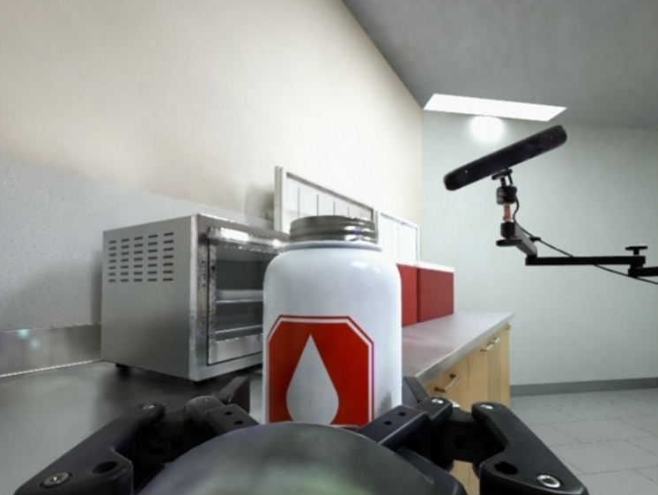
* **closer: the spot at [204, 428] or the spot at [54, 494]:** The spot at [54, 494].
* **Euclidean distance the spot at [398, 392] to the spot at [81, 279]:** 35.5 in.
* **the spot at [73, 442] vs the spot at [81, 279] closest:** The spot at [73, 442].
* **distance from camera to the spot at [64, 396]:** 21.8 in.
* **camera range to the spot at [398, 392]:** 7.2 in.
